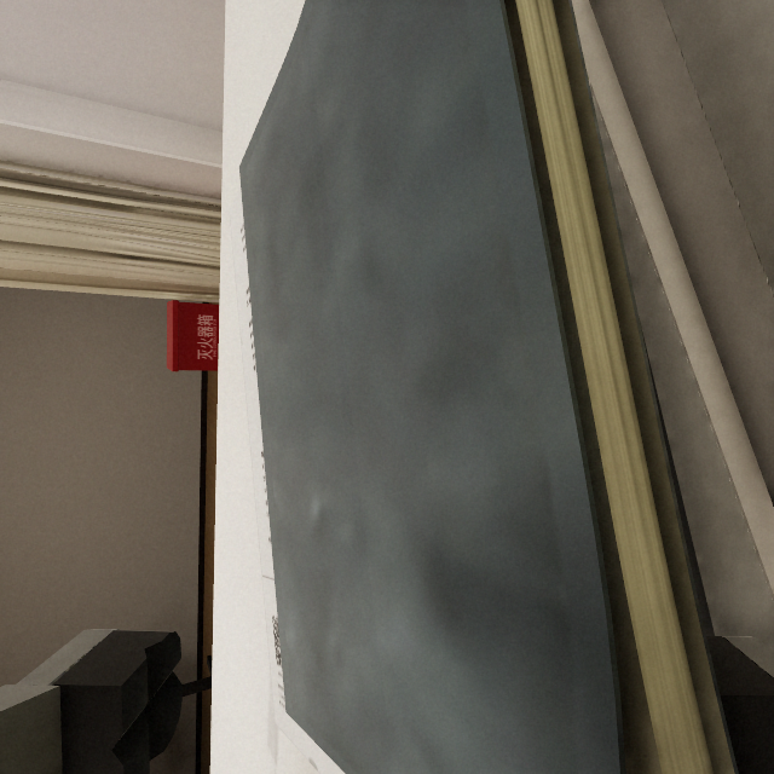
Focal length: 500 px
Is the closest approach of the TCP's axis to the point at (295,501) within 2 in? (yes/no) Yes
How should the TCP move, along its own three axes, to reach the point at (738,166) (inches)? Round it. right: 3, up: 4, forward: 1
Looking at this wrist-camera photo, should the end effector go up or down to be pointed right at the point at (647,289)? up
I need the approach-axis distance from the fingertips to the point at (295,501). Use inches. Round it. 3
Lateral offset direction of the point at (647,289) relative to the TCP: left or right? right
